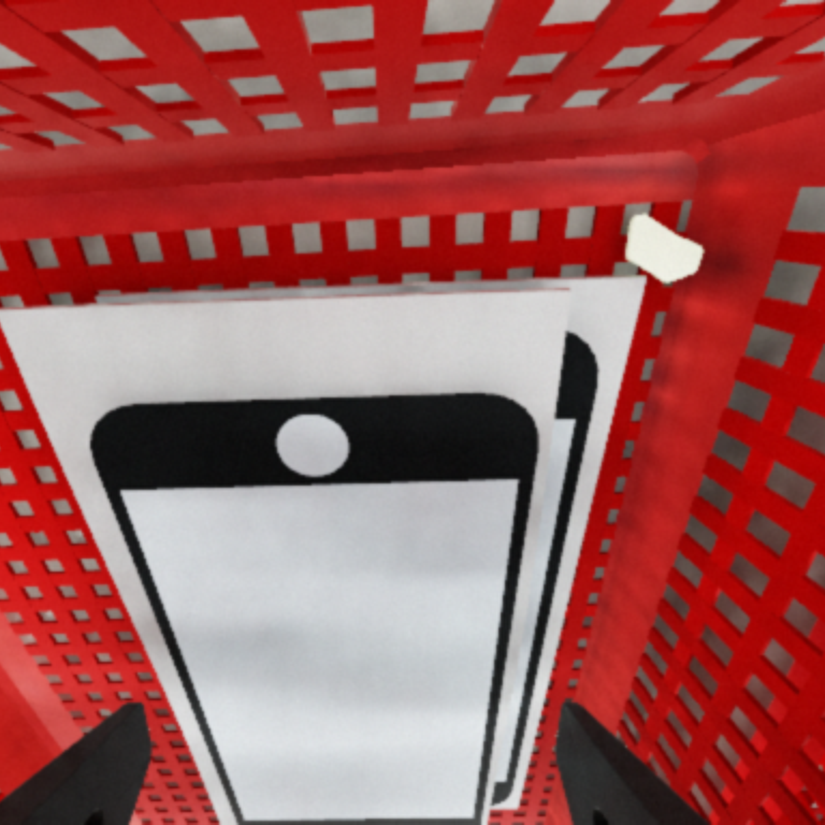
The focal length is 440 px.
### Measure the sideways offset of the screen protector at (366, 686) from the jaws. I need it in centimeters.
Right: 0.2cm.

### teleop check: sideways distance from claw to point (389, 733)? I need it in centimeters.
Right: 0.8cm.

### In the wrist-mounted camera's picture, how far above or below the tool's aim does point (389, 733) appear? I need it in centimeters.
Down: 2.1cm.

